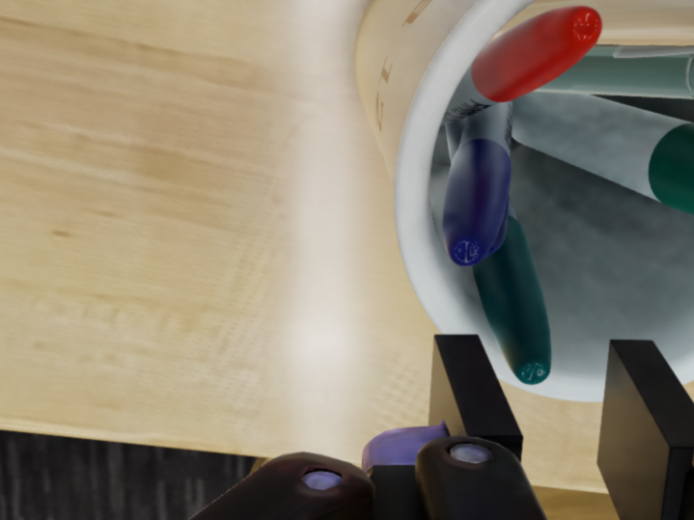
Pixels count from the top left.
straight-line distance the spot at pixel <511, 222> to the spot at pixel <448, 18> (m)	0.044
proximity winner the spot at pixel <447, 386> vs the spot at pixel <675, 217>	spot at pixel <447, 386>
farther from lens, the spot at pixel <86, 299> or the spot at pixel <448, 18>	spot at pixel <86, 299>
